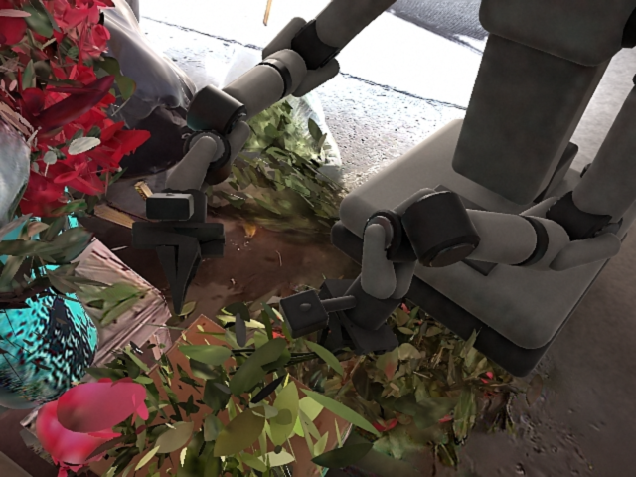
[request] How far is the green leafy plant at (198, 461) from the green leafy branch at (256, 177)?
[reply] roughly 82.5 cm
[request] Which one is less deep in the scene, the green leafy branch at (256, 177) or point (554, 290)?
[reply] point (554, 290)
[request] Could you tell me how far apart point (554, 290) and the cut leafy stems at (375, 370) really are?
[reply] roughly 34.5 cm
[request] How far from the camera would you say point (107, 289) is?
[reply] roughly 71.1 cm
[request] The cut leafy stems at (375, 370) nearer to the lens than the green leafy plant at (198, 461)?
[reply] no
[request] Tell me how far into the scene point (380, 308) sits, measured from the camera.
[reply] roughly 49.9 cm
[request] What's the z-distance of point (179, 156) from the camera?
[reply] roughly 99.1 cm
